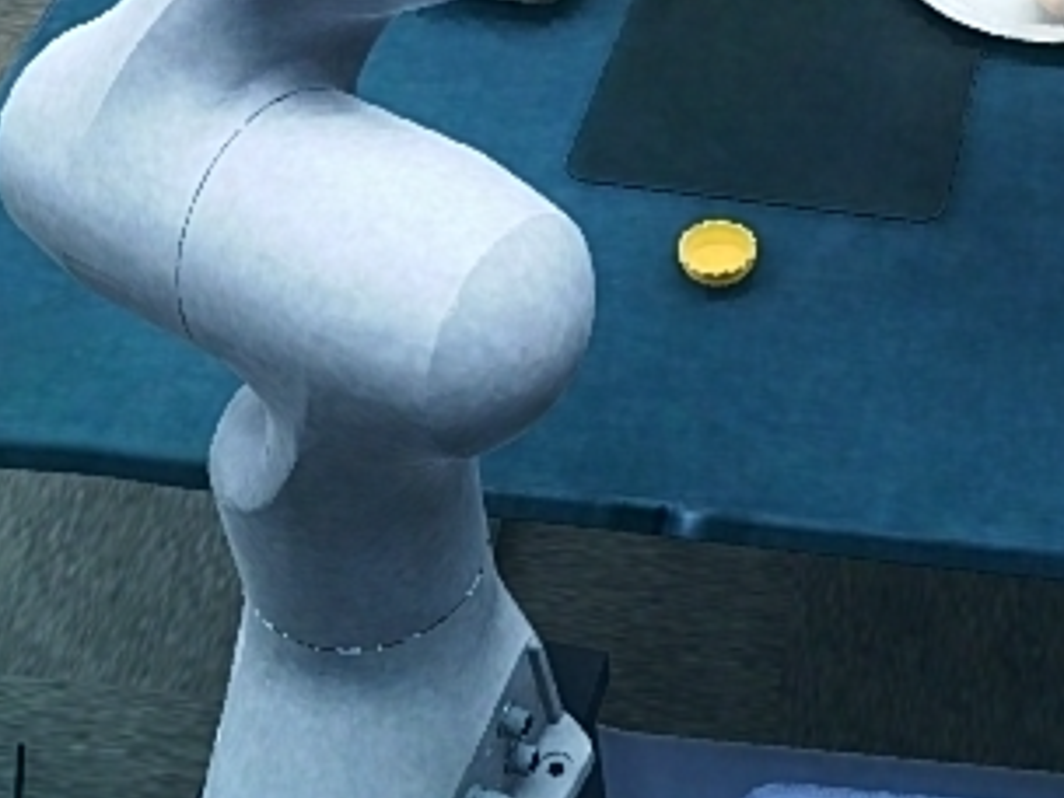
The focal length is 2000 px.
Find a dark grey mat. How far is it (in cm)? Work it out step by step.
Position in the image: (775, 22)
Edges: (613, 44), (972, 87)
Span in pixels = sqrt((972 - 613)^2 + (87 - 44)^2) = 362 px
Actual span: about 24.5 cm
Distance = focal length * actual span / span in pixels = 2000 * 24.5 / 362 = 135.4 cm
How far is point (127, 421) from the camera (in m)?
1.17
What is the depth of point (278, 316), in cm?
68.5
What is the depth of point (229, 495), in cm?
80.3
